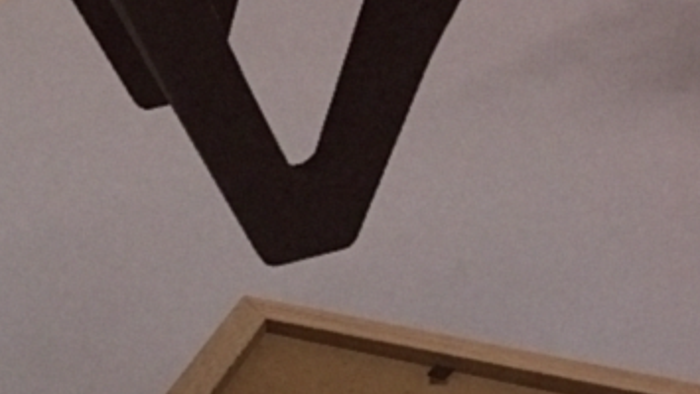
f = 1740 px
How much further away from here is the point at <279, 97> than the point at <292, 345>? 21.5 cm
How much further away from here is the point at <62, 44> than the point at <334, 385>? 26.8 cm
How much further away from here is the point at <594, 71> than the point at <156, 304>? 18.8 cm
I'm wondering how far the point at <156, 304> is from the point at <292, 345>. 7.9 cm
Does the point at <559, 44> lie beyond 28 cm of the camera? Yep
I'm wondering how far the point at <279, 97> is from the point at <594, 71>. 12.2 cm
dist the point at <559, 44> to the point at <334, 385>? 32.5 cm
